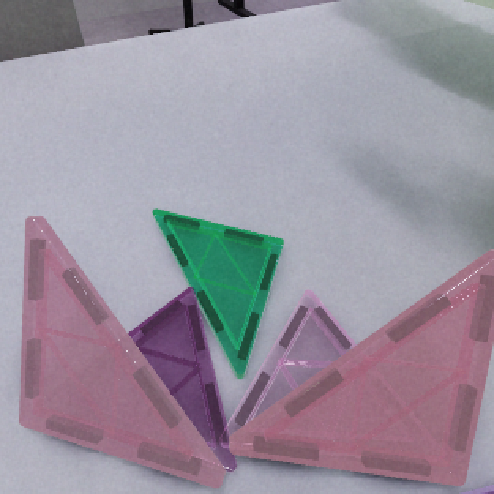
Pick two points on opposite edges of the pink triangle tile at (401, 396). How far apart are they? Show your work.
Physical size ≈ 5.3 cm
Endpoints: (361, 340), (463, 483)
Apparent size = √((463 - 361)² + (483 - 340)²) = 176 px
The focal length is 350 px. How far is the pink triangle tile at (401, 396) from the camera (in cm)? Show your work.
Depth = focal length × physical size / apparent size = 350 × 5.3 / 176 = 10.5 cm
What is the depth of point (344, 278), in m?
0.162
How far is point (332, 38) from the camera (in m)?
0.363
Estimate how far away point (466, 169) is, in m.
0.214
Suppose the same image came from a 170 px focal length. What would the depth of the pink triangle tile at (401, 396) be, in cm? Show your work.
Depth = focal length × physical size / apparent size = 170 × 5.3 / 176 = 5.1 cm
